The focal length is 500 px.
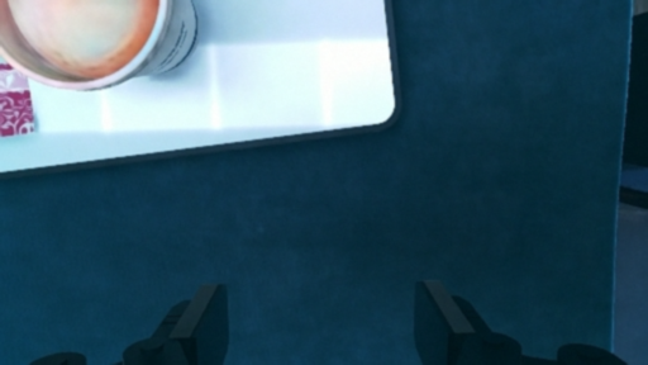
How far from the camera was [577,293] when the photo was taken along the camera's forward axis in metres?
0.301

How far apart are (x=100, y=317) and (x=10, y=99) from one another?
0.138 metres

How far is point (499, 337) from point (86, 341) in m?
0.281

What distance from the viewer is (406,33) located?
10.99 inches

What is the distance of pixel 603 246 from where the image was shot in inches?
11.67

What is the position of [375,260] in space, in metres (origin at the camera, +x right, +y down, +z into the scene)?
(0.031, 0.047, 0.299)

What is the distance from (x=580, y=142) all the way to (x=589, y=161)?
0.49 inches

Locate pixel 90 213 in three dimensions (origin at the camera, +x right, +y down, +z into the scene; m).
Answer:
(-0.139, 0.018, 0.297)

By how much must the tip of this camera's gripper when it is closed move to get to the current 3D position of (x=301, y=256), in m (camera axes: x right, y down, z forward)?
(-0.013, 0.004, 0.147)

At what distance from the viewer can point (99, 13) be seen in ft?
0.596

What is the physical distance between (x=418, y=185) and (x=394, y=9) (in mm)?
100

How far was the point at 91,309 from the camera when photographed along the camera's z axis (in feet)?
1.005

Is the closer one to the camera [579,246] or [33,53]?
[33,53]

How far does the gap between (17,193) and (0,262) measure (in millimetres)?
45

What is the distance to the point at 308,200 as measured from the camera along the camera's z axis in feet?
0.966

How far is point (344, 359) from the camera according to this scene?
0.309m

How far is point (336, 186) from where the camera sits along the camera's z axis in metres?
0.293

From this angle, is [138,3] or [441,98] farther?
[441,98]

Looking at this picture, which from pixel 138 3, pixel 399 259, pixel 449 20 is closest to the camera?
pixel 138 3

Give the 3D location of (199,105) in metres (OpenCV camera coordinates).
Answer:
(-0.070, -0.043, 0.281)

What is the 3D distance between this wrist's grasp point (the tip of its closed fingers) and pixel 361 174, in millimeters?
148

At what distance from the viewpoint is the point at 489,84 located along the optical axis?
283 mm

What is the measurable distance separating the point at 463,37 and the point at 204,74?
14.7cm

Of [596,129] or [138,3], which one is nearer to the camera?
[138,3]

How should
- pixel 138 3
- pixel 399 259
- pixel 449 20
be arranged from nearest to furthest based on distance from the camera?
1. pixel 138 3
2. pixel 449 20
3. pixel 399 259

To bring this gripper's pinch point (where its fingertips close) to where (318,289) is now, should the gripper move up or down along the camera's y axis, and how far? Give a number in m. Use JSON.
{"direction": "down", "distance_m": 0.024}

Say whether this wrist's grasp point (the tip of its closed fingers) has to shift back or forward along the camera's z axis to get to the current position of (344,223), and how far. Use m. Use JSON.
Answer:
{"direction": "forward", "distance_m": 0.144}
